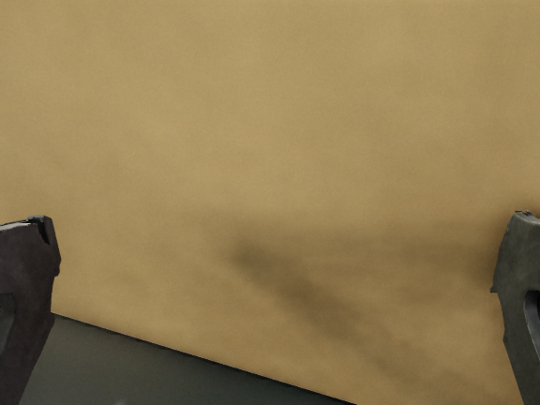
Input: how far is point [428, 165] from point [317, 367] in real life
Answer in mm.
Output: 60 mm
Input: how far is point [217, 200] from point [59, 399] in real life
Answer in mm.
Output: 68 mm
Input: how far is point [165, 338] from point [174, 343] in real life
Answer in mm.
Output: 3 mm
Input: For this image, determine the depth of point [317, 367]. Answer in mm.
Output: 106 mm
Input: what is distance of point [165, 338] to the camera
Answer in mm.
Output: 122 mm
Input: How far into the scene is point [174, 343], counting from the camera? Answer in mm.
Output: 122 mm
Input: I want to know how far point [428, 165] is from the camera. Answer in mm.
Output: 70 mm
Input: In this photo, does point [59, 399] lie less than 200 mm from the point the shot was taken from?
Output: yes
